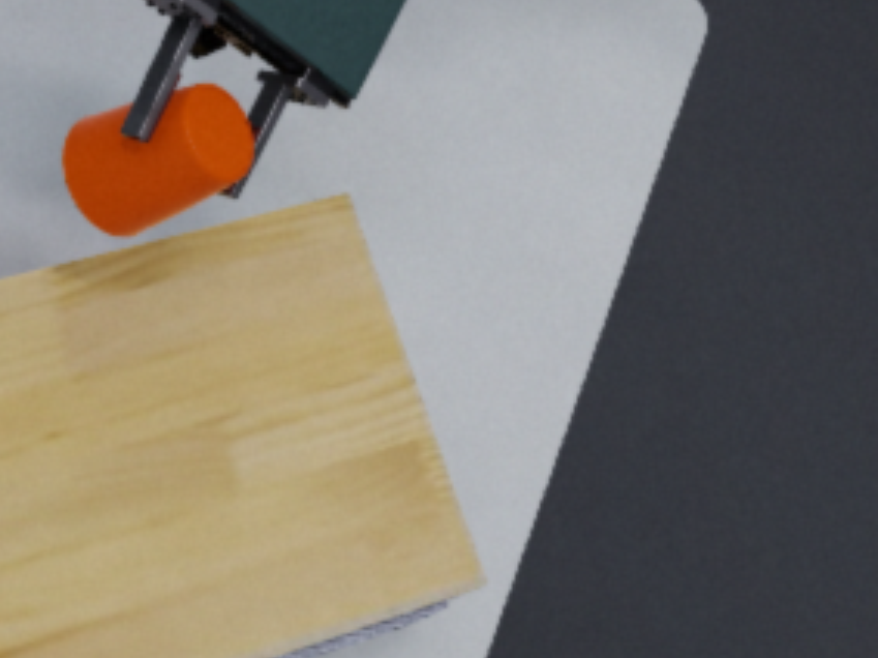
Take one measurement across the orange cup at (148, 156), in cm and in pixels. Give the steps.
Physical size ≈ 10.1 cm
Edge pixels: (71, 195), (241, 110)
Size in the image = √((241 − 71)² + (195 − 110)²) = 190 px
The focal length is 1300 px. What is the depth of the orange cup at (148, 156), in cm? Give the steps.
Depth = focal length × physical size ÷ size in the image = 1300 × 10.1 ÷ 190 = 69.1 cm
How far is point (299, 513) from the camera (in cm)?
76.6
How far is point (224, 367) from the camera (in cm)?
78.8
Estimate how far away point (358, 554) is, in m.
0.764
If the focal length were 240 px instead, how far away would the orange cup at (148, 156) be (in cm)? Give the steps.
Depth = focal length × physical size ÷ size in the image = 240 × 10.1 ÷ 190 = 12.8 cm
